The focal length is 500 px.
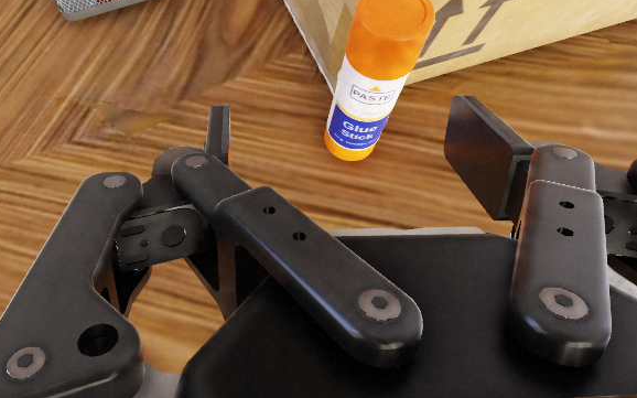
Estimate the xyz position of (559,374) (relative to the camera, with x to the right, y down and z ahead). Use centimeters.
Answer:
(3.0, 2.2, 7.8)

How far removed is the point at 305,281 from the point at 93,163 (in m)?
0.204

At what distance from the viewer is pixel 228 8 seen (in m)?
0.293

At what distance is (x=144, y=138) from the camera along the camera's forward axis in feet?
0.831

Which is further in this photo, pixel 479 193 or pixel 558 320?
pixel 479 193

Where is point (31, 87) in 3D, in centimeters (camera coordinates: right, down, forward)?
(-16.6, -6.3, 25.5)

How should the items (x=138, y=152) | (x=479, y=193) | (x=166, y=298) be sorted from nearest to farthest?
(x=479, y=193)
(x=166, y=298)
(x=138, y=152)

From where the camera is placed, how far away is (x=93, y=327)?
0.073m

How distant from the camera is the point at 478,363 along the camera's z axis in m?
0.078

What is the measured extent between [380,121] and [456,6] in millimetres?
61

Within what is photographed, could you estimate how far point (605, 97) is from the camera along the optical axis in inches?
11.77

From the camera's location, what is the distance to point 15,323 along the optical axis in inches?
2.81

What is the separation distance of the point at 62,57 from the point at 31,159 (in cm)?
6.8

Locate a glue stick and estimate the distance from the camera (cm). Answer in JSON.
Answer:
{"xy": [358, 138], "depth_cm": 24.1}

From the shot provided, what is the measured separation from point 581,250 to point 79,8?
0.919ft

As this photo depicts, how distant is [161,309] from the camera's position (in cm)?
22.4

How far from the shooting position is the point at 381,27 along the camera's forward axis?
0.176 m

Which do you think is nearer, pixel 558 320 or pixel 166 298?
pixel 558 320
